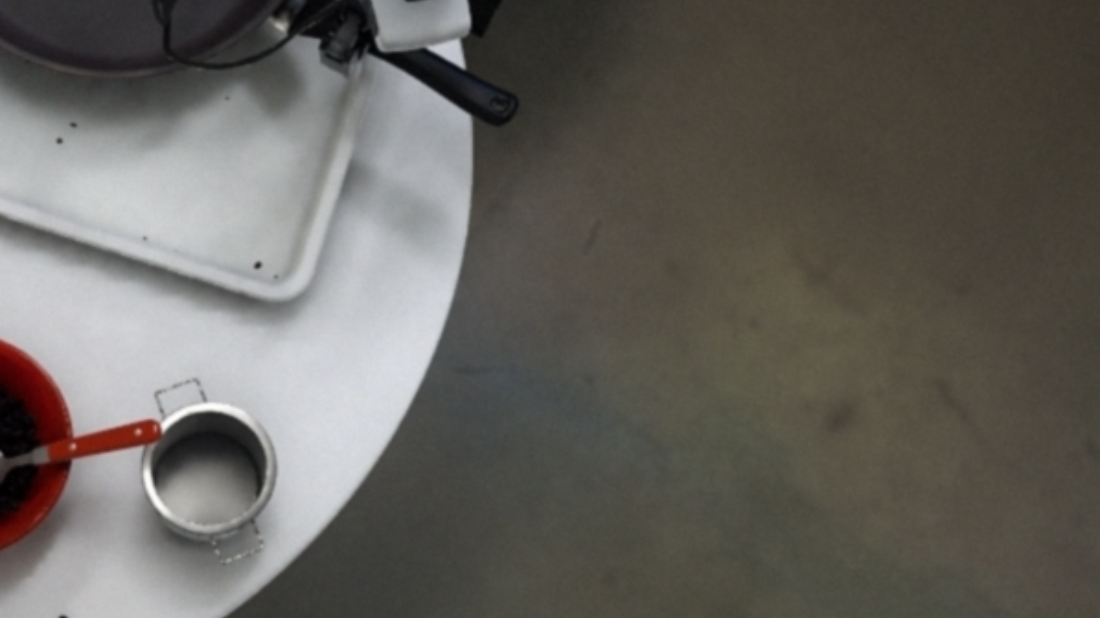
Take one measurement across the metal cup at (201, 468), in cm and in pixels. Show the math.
Physical size ~ 9.6 cm
Edges: (141, 458), (275, 482)
Size in the image = sqrt((275 - 141)**2 + (482 - 458)**2) = 136 px
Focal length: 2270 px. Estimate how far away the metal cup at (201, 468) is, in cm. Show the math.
Distance from the camera = focal length * physical size / size in the image = 2270 * 9.6 / 136 = 160.2 cm
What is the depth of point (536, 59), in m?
2.589
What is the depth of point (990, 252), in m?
2.581
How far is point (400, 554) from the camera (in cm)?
241.5
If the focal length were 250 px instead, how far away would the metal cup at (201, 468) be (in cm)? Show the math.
Distance from the camera = focal length * physical size / size in the image = 250 * 9.6 / 136 = 17.6 cm
